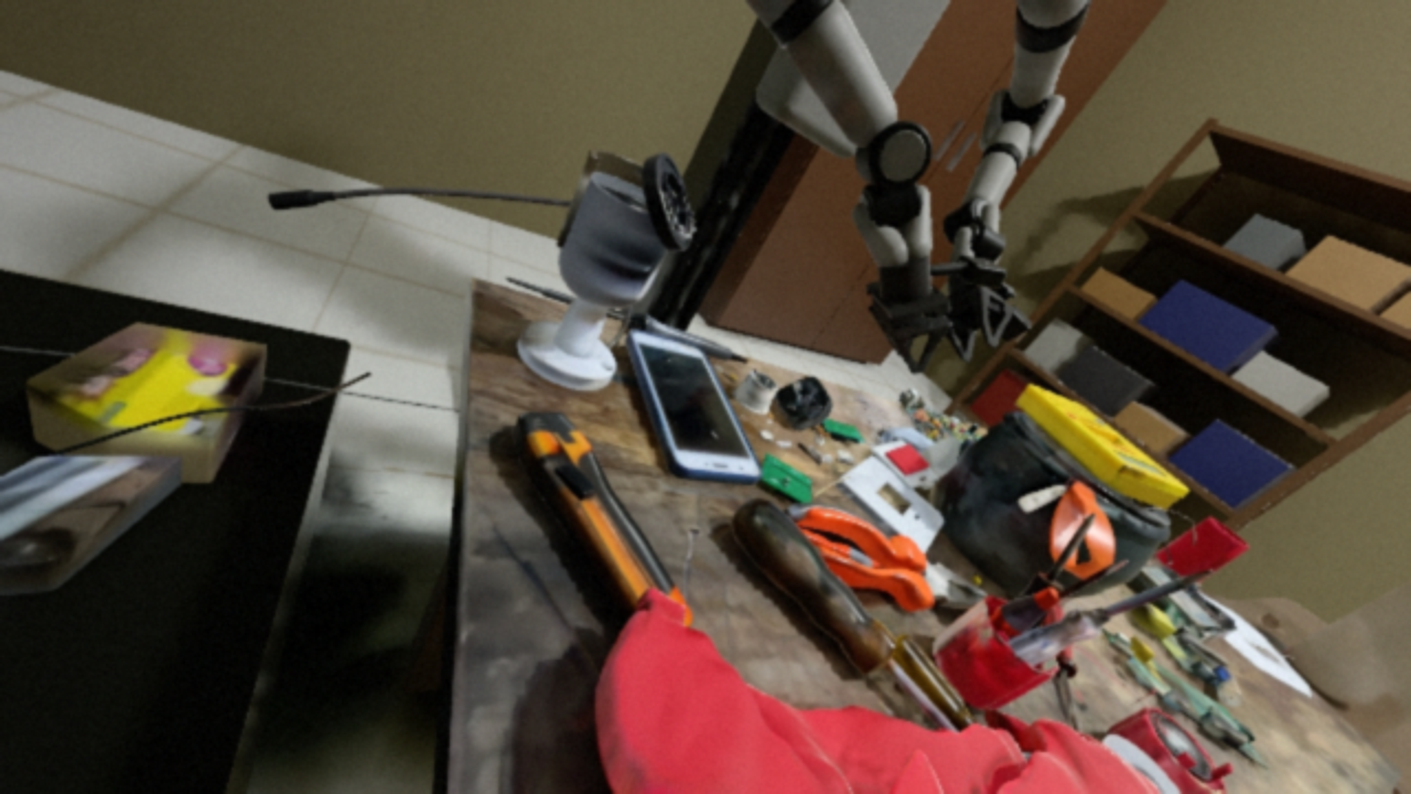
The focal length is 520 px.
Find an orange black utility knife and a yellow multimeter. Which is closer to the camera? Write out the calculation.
Orange black utility knife: at (567, 495), depth ≈ 26.5 cm
Yellow multimeter: at (1057, 422), depth ≈ 47.5 cm
Comparison: 26.5 < 47.5
Closer: orange black utility knife
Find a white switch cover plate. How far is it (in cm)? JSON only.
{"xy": [869, 477], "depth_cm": 47.6}
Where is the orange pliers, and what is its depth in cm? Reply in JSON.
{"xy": [905, 572], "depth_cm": 35.6}
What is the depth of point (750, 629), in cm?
28.1
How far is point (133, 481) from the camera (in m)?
0.355
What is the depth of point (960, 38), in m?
1.633
